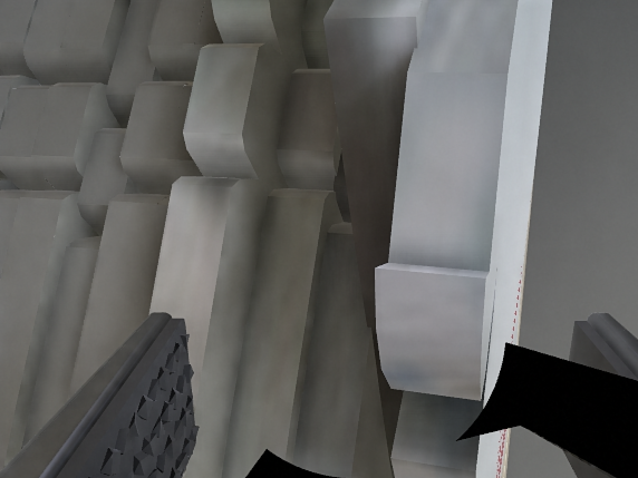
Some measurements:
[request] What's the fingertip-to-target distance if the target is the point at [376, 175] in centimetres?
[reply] 4.2
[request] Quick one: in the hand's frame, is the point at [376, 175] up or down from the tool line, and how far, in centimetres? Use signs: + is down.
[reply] -3.1
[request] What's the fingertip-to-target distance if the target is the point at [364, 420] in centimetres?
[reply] 5.4
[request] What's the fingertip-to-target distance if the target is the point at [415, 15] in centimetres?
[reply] 6.2
